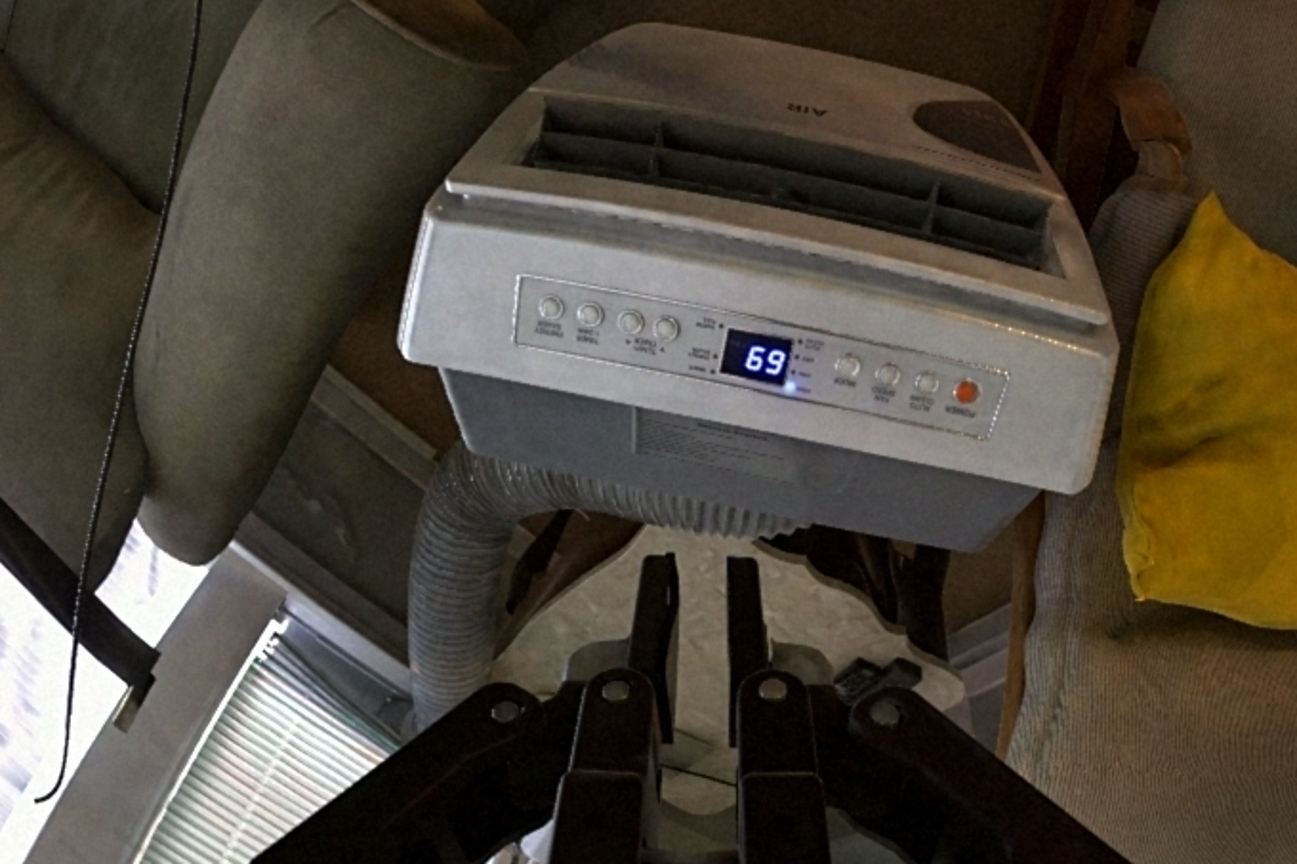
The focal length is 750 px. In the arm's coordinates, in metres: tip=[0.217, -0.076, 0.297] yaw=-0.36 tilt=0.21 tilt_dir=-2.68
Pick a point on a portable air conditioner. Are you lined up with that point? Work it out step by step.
Portable air conditioner: at (855, 363)
Where the gripper would land: (798, 155)
Error right in the picture ~ 0.044 m
Error up in the picture ~ -0.102 m
Picture right, in the arm's axes = (cos(yaw), sin(yaw)) = (cos(-0.36), sin(-0.36)) = (0.936, -0.352)
Picture up, in the arm's axes = (-sin(yaw), cos(yaw)) = (0.352, 0.936)
Move = error right * picture right + error up * picture up = 0.044 * (0.936, -0.352) + (-0.102) * (0.352, 0.936) = (0.005, -0.111) m
New position = tip + move = (0.217, -0.076) + (0.005, -0.111) = (0.222, -0.187) m
Length of the move = sqrt(0.005**2 + (-0.111)**2) = 0.111 m
Lined up (within 0.02 m)? 0.111 >= 0.02, so no
